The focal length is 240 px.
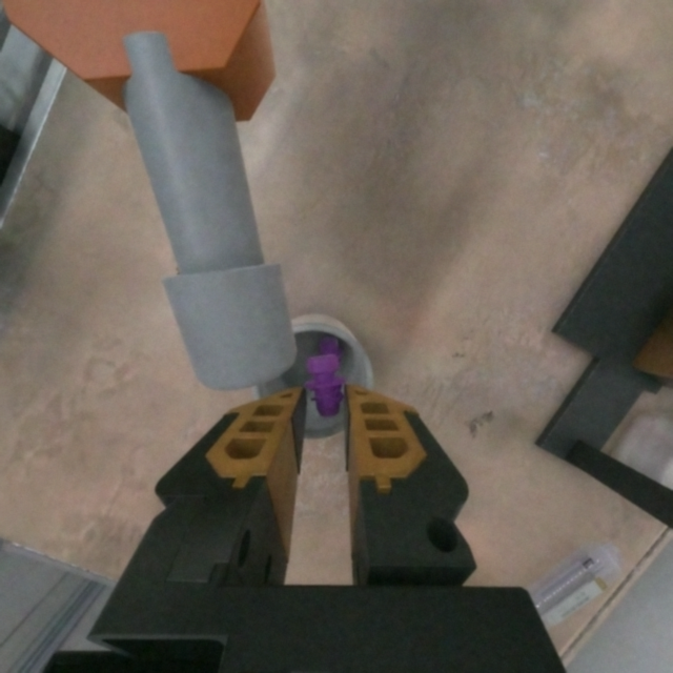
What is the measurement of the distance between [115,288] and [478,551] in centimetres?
43.8

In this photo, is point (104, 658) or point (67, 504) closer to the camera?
point (104, 658)

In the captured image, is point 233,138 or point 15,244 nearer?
point 233,138

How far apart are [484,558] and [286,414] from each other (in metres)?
0.332

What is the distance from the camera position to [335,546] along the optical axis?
0.252 meters

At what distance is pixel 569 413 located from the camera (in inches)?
9.36

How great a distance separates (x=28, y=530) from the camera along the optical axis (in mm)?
226

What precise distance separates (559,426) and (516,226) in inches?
7.69

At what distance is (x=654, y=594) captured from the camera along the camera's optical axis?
1.005 ft

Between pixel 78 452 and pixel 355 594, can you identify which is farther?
pixel 78 452

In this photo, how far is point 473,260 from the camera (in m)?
0.217

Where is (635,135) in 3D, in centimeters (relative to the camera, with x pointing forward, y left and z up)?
(21.0, -25.6, 17.3)

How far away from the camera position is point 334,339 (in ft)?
0.648

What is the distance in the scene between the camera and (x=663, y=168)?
21.0 centimetres

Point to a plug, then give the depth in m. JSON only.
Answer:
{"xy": [324, 370], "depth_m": 0.116}

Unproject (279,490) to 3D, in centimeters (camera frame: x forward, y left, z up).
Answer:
(7.3, 1.7, -4.6)

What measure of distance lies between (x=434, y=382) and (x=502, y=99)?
0.241 meters

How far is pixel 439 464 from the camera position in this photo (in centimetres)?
6.4
